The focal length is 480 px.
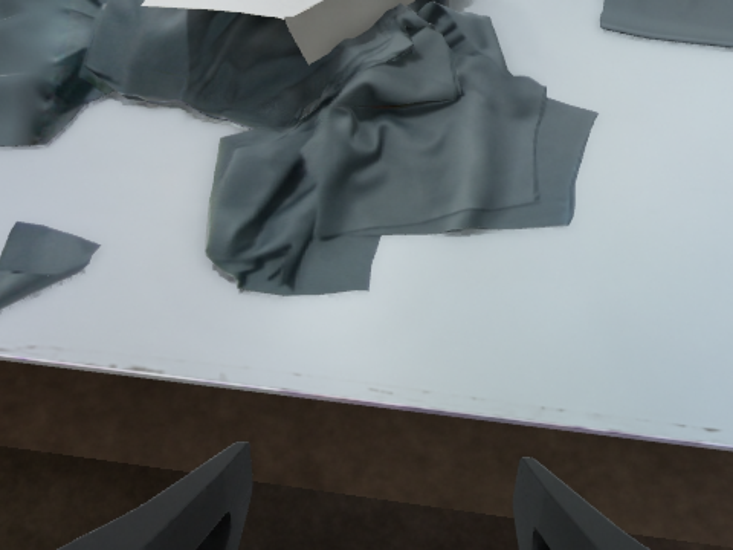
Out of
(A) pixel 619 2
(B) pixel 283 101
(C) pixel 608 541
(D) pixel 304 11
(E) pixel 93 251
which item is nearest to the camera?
(C) pixel 608 541

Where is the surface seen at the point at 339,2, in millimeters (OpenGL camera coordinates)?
(-17, 179, -317)

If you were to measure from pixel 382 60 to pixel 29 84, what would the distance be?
0.26 metres

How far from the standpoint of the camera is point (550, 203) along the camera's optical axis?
336 millimetres

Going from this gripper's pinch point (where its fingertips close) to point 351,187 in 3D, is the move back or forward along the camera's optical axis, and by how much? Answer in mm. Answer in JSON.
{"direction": "forward", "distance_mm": 227}

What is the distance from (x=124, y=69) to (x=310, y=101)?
150mm

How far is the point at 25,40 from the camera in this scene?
0.38m

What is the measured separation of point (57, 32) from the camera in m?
0.38

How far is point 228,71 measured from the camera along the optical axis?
361 mm

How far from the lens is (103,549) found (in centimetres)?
6.5

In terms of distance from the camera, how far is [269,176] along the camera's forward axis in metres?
0.33

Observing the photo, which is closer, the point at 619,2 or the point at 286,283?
the point at 286,283

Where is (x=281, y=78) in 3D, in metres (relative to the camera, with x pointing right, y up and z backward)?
(-0.061, 0.143, -0.354)

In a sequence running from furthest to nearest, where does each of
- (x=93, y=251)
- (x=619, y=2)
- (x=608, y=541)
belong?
(x=619, y=2) > (x=93, y=251) > (x=608, y=541)

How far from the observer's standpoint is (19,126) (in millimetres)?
370

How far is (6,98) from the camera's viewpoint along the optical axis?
1.200 ft

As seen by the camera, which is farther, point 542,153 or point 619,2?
point 619,2

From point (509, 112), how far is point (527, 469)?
0.32 meters

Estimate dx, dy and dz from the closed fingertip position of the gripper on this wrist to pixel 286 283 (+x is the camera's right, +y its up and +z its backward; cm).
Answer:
(-5.6, 4.0, -20.6)

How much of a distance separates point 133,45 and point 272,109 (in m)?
0.12

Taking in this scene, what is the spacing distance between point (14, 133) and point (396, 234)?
0.30 meters

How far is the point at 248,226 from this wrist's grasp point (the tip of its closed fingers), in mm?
237

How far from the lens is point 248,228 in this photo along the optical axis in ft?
1.05

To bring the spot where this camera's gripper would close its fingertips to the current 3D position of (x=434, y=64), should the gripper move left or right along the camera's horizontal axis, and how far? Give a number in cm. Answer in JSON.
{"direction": "right", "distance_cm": 4.6}

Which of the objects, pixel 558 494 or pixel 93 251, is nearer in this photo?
pixel 558 494

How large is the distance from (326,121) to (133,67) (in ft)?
0.55

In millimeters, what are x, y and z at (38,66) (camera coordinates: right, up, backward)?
(-250, 159, -376)
